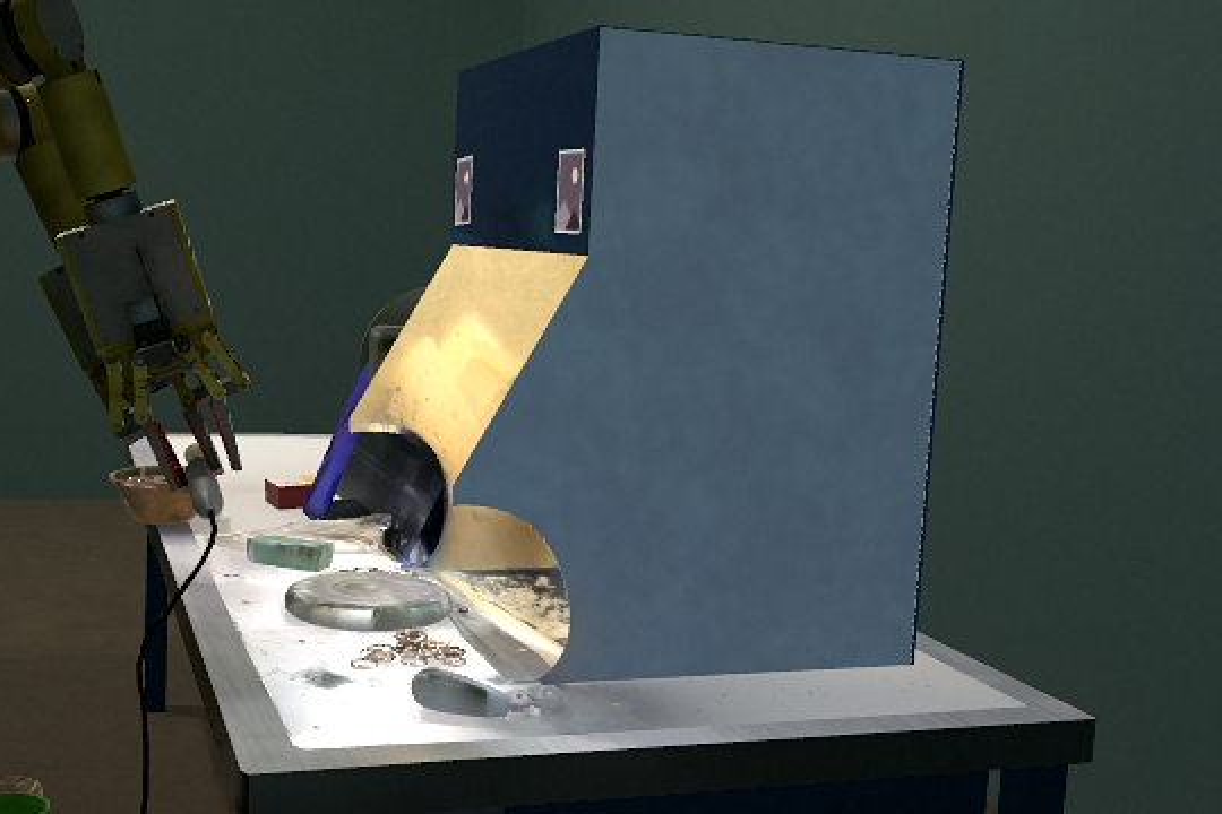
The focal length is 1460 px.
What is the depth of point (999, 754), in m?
0.933
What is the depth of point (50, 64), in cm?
105.4
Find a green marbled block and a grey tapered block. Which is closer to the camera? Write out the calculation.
Green marbled block: at (265, 552), depth: about 126.6 cm
Grey tapered block: at (428, 681), depth: about 89.5 cm
Comparison: 89.5 < 126.6
Answer: grey tapered block
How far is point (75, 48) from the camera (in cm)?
107.5
